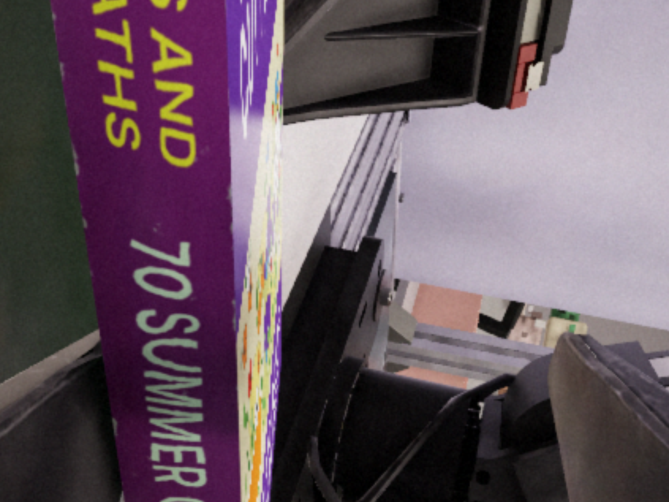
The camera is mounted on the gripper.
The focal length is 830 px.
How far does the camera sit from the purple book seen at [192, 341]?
From the lens, the purple book seen at [192, 341] is about 116 mm away.

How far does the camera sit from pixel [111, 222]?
From the lens, pixel [111, 222] is about 106 mm away.

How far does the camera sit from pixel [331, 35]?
From the lens, pixel [331, 35] is about 242 mm away.

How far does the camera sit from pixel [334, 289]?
From the lens, pixel [334, 289] is about 400 mm away.

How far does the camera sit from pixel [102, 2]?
From the lens, pixel [102, 2] is about 90 mm away.

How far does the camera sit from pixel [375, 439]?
From the lens, pixel [375, 439] is about 339 mm away.

